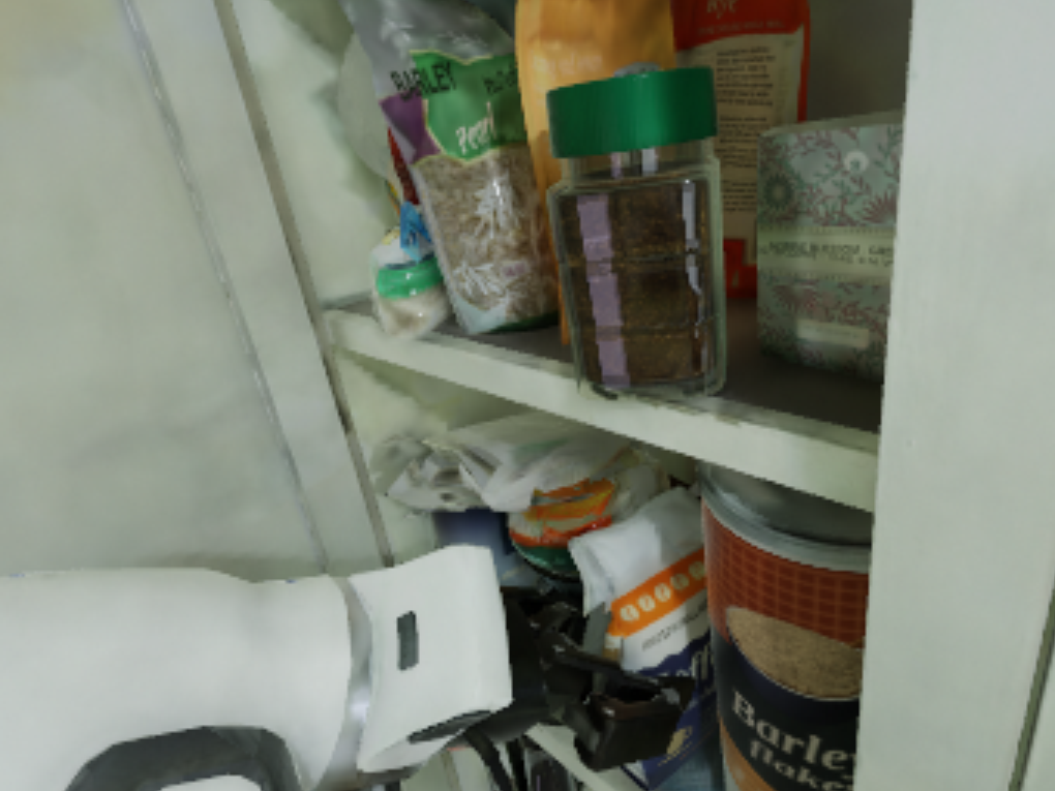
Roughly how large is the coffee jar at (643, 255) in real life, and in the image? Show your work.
Real size ≈ 9.2 cm
Opposite edges: (628, 152), (664, 399)
Apparent size = sqrt((664 - 628)^2 + (399 - 152)^2) = 250 px
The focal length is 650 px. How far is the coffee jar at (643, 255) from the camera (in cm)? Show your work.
Depth = focal length * real size / apparent size = 650 * 9.2 / 250 = 23.9 cm
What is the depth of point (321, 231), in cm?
47.4
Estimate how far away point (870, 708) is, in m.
0.217
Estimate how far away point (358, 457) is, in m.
0.508
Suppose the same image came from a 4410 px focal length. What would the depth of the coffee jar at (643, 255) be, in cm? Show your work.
Depth = focal length * real size / apparent size = 4410 * 9.2 / 250 = 162.3 cm
